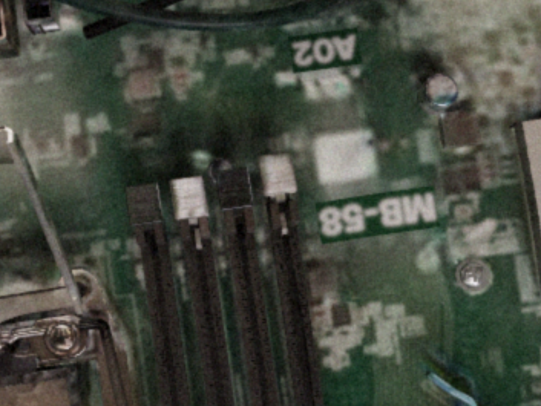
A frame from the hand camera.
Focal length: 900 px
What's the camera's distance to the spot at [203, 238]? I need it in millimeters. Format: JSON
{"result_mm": 207}
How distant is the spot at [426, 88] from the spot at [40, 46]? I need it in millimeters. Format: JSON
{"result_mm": 93}
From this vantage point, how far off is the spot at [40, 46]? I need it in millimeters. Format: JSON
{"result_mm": 219}
